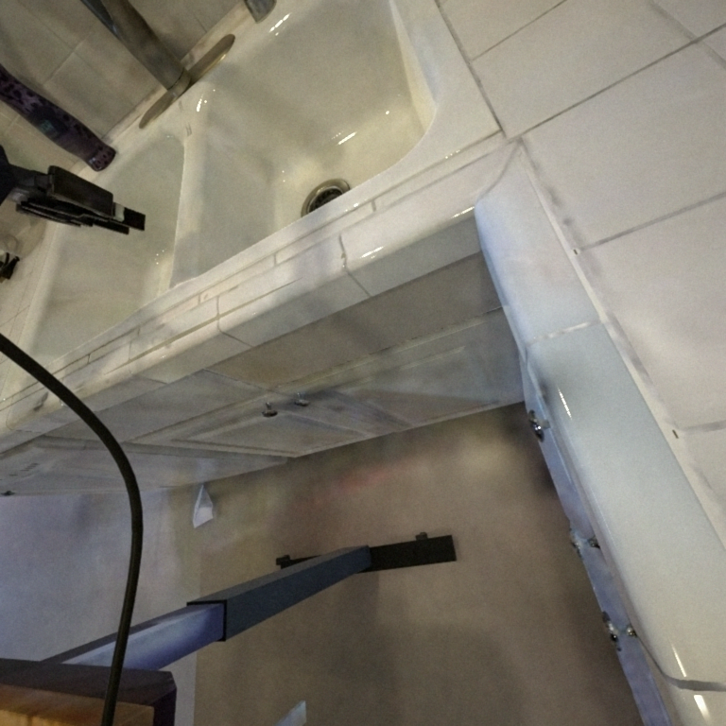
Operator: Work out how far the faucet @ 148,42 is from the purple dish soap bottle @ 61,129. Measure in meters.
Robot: approx. 0.236 m
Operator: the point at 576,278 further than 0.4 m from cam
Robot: no
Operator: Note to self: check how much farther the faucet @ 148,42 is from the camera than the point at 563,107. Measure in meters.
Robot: approx. 0.298 m
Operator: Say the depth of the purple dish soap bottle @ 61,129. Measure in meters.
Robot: approx. 0.594 m
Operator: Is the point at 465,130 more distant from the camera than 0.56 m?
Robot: no
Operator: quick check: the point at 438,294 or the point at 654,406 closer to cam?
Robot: the point at 654,406
